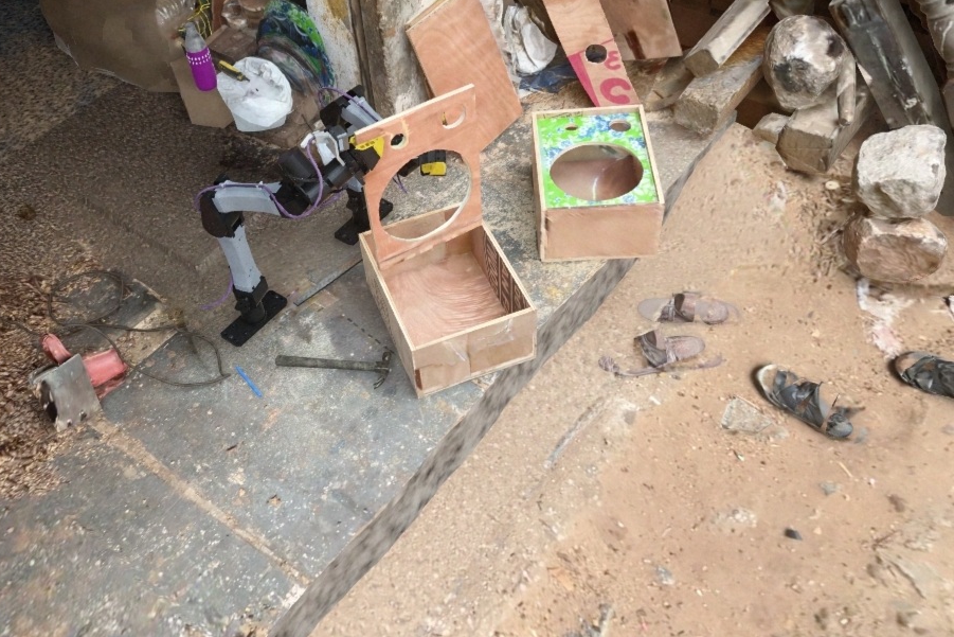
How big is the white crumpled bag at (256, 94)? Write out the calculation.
True span ≈ 21.3 cm
Edges: (229, 108), (290, 78)
Span in the image = sqrt((290 - 229)^2 + (108 - 78)^2) = 68 px
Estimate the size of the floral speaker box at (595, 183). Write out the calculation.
True span ≈ 33.8 cm
Edges: (533, 188), (659, 179)
Span in the image = sqrt((659 - 533)^2 + (188 - 179)^2) = 126 px
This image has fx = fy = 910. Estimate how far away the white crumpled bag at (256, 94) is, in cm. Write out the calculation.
Depth = focal length * true span / span in the image = 910 * 21.3 / 68 = 285.0 cm
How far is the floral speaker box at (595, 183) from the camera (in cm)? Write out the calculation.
Depth = focal length * true span / span in the image = 910 * 33.8 / 126 = 244.1 cm
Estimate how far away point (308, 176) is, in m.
1.92
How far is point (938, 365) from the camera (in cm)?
249.0
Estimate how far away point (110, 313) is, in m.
2.51
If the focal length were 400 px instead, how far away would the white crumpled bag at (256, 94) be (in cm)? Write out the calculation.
Depth = focal length * true span / span in the image = 400 * 21.3 / 68 = 125.3 cm
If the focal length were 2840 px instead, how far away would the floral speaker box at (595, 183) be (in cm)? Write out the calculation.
Depth = focal length * true span / span in the image = 2840 * 33.8 / 126 = 761.8 cm
